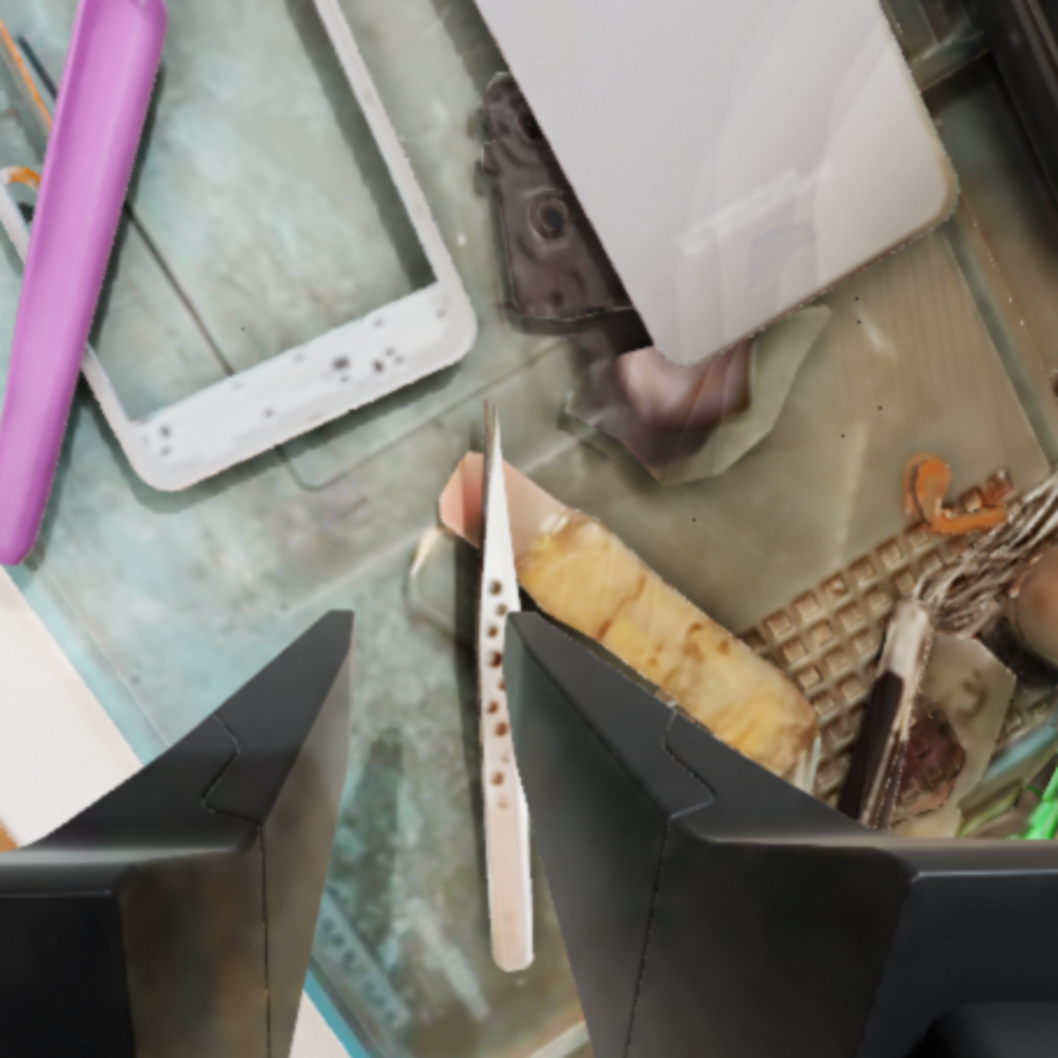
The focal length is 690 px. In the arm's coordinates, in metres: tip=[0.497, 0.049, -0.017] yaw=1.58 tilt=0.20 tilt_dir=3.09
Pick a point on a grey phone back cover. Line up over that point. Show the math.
Grey phone back cover: at (687, 61)
Where the gripper would land: (415, 569)
Error right in the image: about 0.050 m
Error up in the image: about 0.106 m
Image right, in the arm's axes = (cos(yaw), sin(yaw)) = (cos(1.58), sin(1.58)) = (-0.009, 1.000)
Image up, in the arm's axes = (-sin(yaw), cos(yaw)) = (-1.000, -0.009)
Move = error right * image right + error up * image up = 0.050 * (-0.009, 1.000) + 0.106 * (-1.000, -0.009) = (-0.106, 0.049) m
New position = tip + move = (0.497, 0.049) + (-0.106, 0.049) = (0.391, 0.098) m
Distance to move = sqrt((-0.106)^2 + 0.049^2) = 0.117 m
Lined up to begin with (within 0.02 m)? 0.117 >= 0.02, so no
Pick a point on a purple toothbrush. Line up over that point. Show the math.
Purple toothbrush: at (112, 3)
Where the gripper would land: (415, 569)
Error right in the image: about -0.057 m
Error up in the image: about 0.105 m
Image right, in the arm's axes = (cos(yaw), sin(yaw)) = (cos(1.58), sin(1.58)) = (-0.009, 1.000)
Image up, in the arm's axes = (-sin(yaw), cos(yaw)) = (-1.000, -0.009)
Move = error right * image right + error up * image up = -0.057 * (-0.009, 1.000) + 0.105 * (-1.000, -0.009) = (-0.104, -0.058) m
New position = tip + move = (0.497, 0.049) + (-0.104, -0.058) = (0.393, -0.009) m
Distance to move = sqrt((-0.104)^2 + (-0.058)^2) = 0.119 m
Lined up to begin with (within 0.02 m)? 0.119 >= 0.02, so no
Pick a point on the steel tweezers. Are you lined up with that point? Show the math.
Steel tweezers: at (515, 891)
Where the gripper would land: (415, 569)
Error right in the image: about 0.024 m
Error up in the image: about -0.072 m
Image right, in the arm's axes = (cos(yaw), sin(yaw)) = (cos(1.58), sin(1.58)) = (-0.009, 1.000)
Image up, in the arm's axes = (-sin(yaw), cos(yaw)) = (-1.000, -0.009)
Move = error right * image right + error up * image up = 0.024 * (-0.009, 1.000) + (-0.072) * (-1.000, -0.009) = (0.072, 0.025) m
New position = tip + move = (0.497, 0.049) + (0.072, 0.025) = (0.569, 0.074) m
Distance to move = sqrt(0.072^2 + 0.025^2) = 0.076 m
Lined up (within 0.02 m)? 0.076 >= 0.02, so no
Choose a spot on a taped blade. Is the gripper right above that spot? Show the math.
Taped blade: at (738, 694)
Where the gripper would land: (415, 569)
Error right in the image: about 0.073 m
Error up in the image: about -0.026 m
Image right, in the arm's axes = (cos(yaw), sin(yaw)) = (cos(1.58), sin(1.58)) = (-0.009, 1.000)
Image up, in the arm's axes = (-sin(yaw), cos(yaw)) = (-1.000, -0.009)
Move = error right * image right + error up * image up = 0.073 * (-0.009, 1.000) + (-0.026) * (-1.000, -0.009) = (0.025, 0.073) m
New position = tip + move = (0.497, 0.049) + (0.025, 0.073) = (0.522, 0.122) m
Distance to move = sqrt(0.025^2 + 0.073^2) = 0.077 m
Lined up (within 0.02 m)? 0.077 >= 0.02, so no
